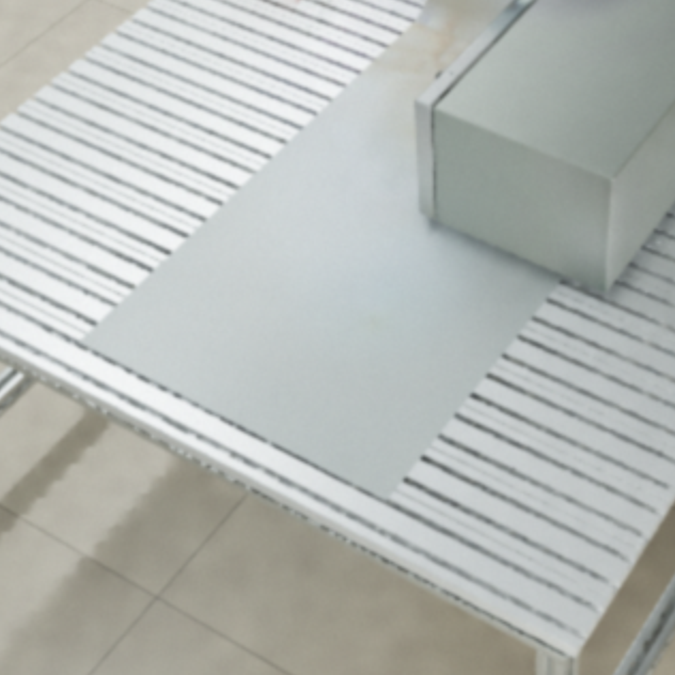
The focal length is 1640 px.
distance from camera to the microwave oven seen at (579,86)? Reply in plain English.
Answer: From the look of it, the microwave oven seen at (579,86) is 2.22m from the camera.
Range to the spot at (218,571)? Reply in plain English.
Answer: Seen from the camera, the spot at (218,571) lies at a depth of 2.80m.
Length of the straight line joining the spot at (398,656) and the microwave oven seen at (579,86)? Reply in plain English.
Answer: Measured point to point, the spot at (398,656) and the microwave oven seen at (579,86) are 0.99m apart.
